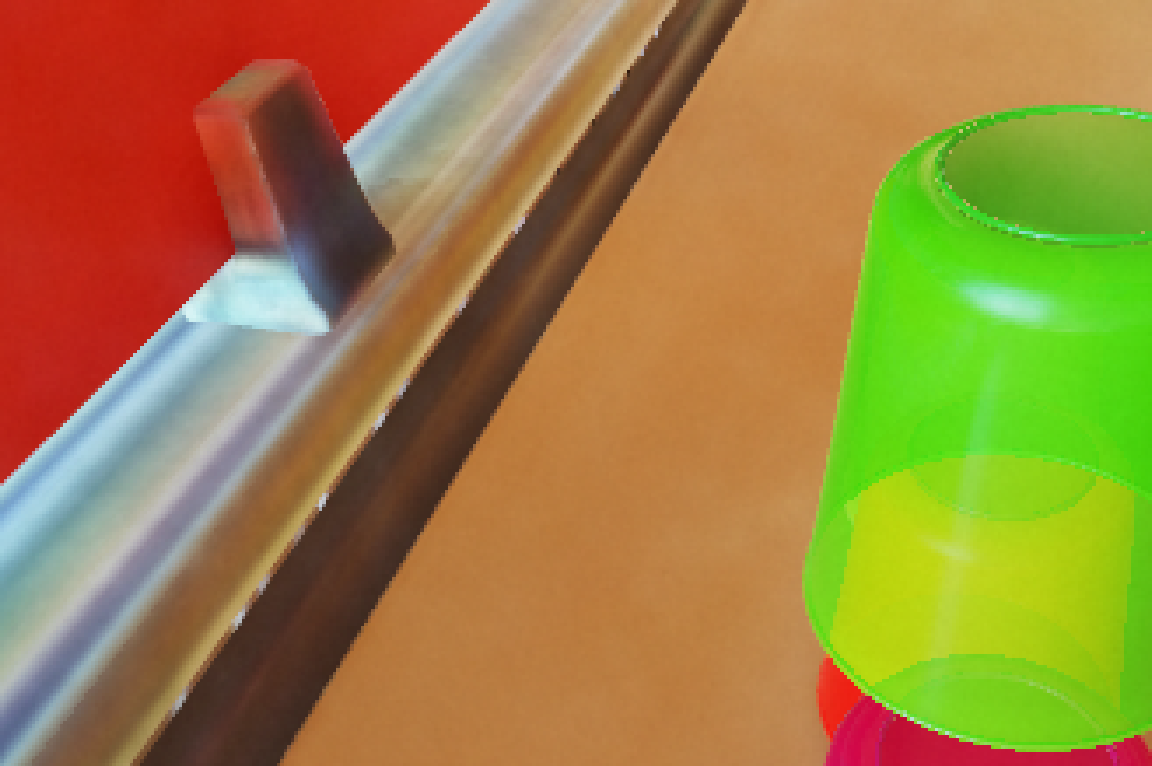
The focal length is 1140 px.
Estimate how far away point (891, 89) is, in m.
0.582
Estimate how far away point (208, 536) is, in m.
0.298
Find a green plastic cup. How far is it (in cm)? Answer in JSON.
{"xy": [1139, 376], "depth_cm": 14.7}
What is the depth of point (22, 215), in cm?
27.3
